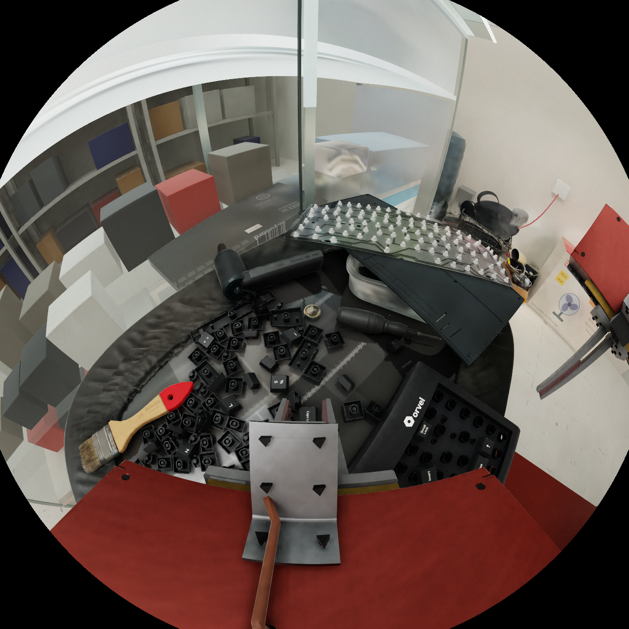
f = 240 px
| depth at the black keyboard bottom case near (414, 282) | 24 cm. |
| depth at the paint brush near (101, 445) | 15 cm. |
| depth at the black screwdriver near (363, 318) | 24 cm. |
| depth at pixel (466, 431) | 17 cm. |
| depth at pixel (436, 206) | 99 cm. |
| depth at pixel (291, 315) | 27 cm. |
